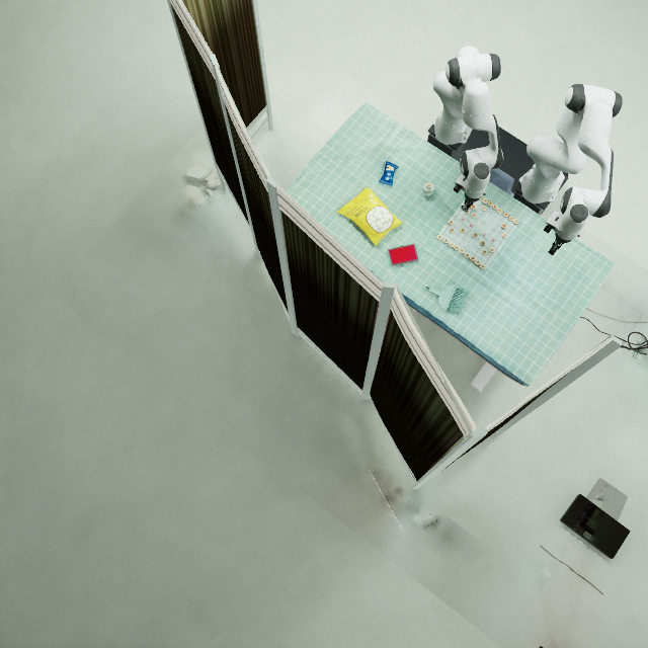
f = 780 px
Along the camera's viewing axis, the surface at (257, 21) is 12.0ft out.
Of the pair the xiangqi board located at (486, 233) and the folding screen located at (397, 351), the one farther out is the xiangqi board.
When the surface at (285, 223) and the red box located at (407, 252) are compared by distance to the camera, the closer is the surface at (285, 223).
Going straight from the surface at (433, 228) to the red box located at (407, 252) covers 0.6ft.
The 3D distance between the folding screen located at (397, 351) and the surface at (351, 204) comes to 3.5ft.
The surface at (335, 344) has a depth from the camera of 11.8ft.
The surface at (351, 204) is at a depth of 11.8ft.
